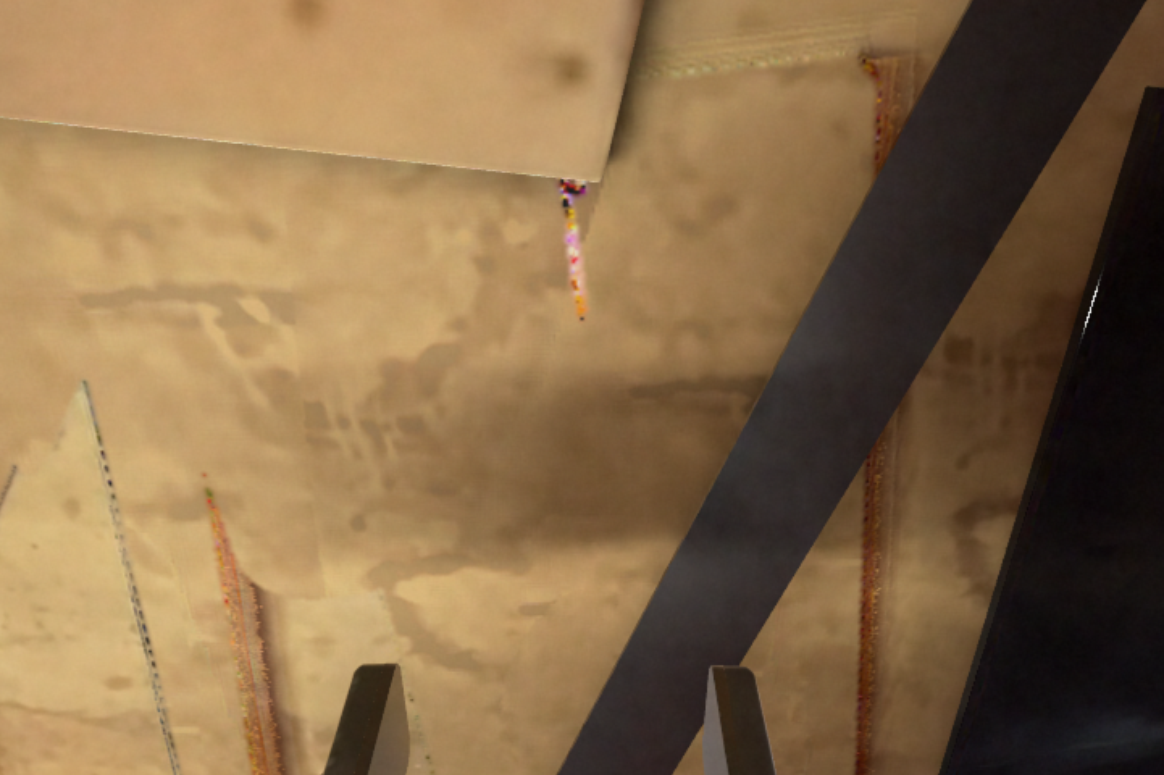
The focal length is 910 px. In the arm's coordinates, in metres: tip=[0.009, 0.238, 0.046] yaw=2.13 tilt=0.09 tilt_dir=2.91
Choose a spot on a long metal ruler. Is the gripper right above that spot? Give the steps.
Long metal ruler: at (809, 428)
Going straight down, the gripper lands at: (549, 554)
Offset right in the picture ≈ 0.051 m
Offset up in the picture ≈ 0.028 m
Picture right, in the arm's axes = (cos(yaw), sin(yaw)) = (cos(2.13), sin(2.13)) = (-0.531, 0.848)
Picture up, in the arm's axes = (-sin(yaw), cos(yaw)) = (-0.848, -0.531)
Move = offset right × picture right + offset up × picture up = 0.051 × (-0.531, 0.848) + 0.028 × (-0.848, -0.531) = (-0.051, 0.028) m
New position = tip + move = (0.009, 0.238) + (-0.051, 0.028) = (-0.042, 0.266) m
Length of the move = √((-0.051)² + 0.028²) = 0.058 m
Lined up (within 0.02 m)? 0.058 ≥ 0.02, so no
